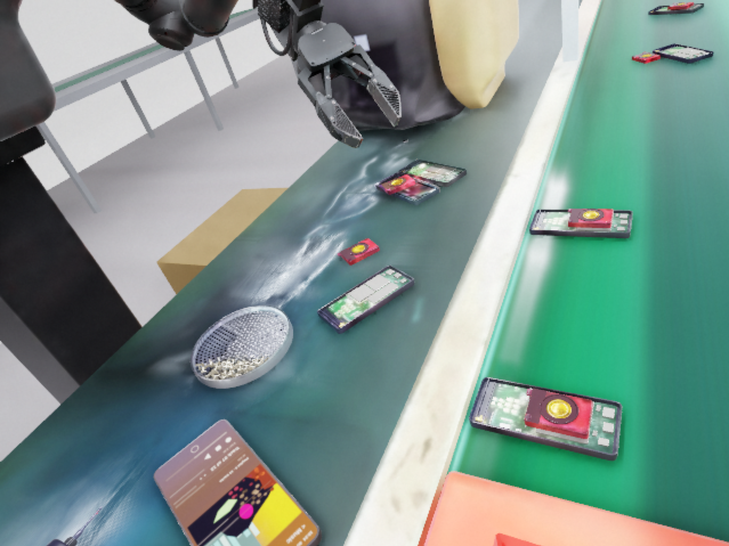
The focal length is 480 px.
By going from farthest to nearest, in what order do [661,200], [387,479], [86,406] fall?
[661,200] → [86,406] → [387,479]

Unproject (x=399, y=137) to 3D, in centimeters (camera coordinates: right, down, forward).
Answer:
(7.1, -27.3, 96.4)

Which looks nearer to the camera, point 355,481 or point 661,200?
point 355,481

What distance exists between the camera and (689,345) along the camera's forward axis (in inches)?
16.27

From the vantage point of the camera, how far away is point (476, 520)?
31.9 cm

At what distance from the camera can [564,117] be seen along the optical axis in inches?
33.86

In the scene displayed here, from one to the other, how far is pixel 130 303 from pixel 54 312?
1618 millimetres

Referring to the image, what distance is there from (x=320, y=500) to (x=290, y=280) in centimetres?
32.1

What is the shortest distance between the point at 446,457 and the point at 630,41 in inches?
44.85

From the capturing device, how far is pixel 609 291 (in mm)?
489

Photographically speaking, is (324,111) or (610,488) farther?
(324,111)

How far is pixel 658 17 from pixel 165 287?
84.05 inches

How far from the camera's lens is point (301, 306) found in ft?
1.929

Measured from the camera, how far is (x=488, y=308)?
0.499m

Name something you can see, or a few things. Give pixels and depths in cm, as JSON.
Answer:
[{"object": "dark rectangular case", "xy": [421, 190], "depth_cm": 73.8}, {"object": "round perforated tray", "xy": [261, 328], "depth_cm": 56.0}, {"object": "smartphone", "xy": [215, 495], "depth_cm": 39.3}]

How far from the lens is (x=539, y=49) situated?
120.7cm

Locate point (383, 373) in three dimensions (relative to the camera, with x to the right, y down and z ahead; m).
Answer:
(0.019, 0.097, 0.465)

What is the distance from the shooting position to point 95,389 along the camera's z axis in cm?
56.0
